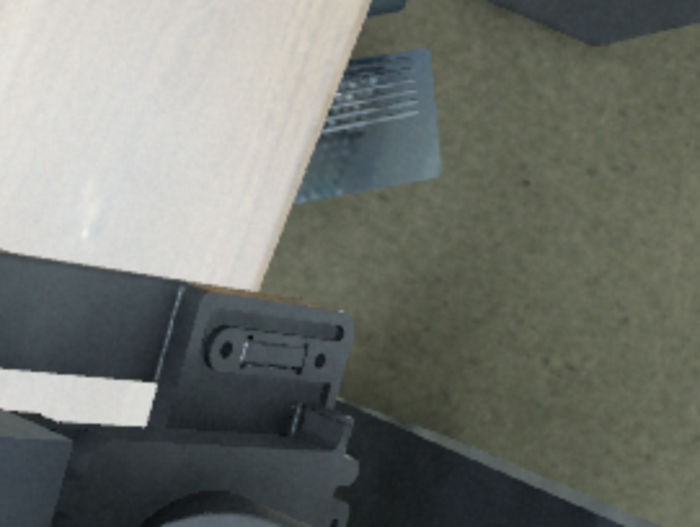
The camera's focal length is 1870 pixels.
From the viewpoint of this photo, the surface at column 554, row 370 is 5.3 ft away.
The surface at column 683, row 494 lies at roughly 5.4 ft from the camera.
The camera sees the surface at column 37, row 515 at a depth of 0.9 ft.
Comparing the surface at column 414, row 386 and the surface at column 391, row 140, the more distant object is the surface at column 414, row 386.
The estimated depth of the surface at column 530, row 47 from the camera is 5.3 ft.
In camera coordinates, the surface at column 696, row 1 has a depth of 4.4 ft.
